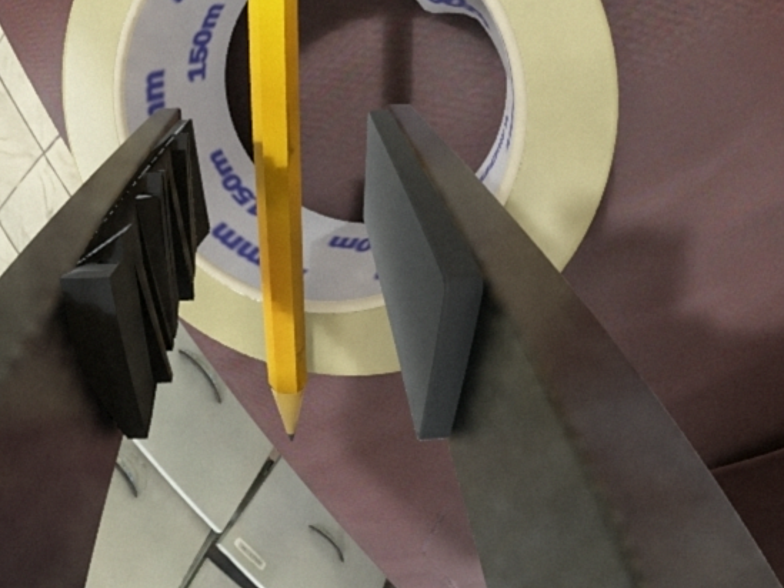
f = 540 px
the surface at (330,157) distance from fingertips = 2.4 inches
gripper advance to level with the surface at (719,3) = 1.1 inches
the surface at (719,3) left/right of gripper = right
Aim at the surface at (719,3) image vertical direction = up
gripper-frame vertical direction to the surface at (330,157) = down
